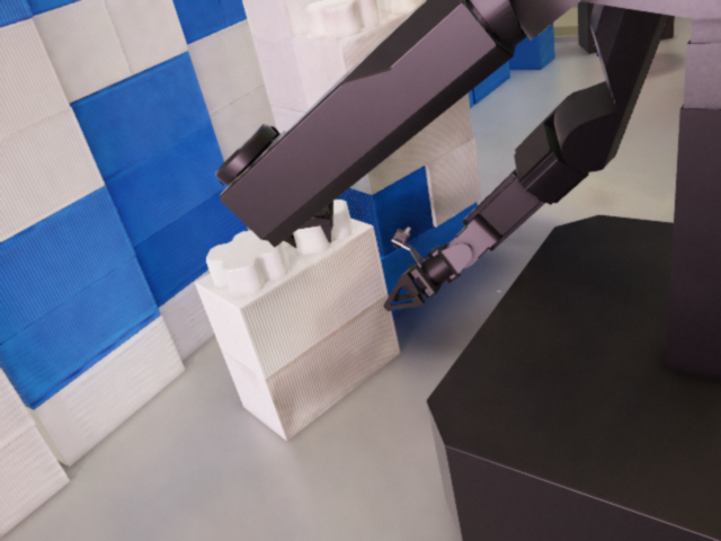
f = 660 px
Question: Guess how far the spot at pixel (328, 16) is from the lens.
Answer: roughly 1.184 m

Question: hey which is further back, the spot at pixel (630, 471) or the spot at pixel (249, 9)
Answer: the spot at pixel (249, 9)

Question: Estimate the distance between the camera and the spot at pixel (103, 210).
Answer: roughly 1.229 m

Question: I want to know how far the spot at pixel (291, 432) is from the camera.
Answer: roughly 1.215 m

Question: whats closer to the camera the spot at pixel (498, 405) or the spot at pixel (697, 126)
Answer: the spot at pixel (697, 126)

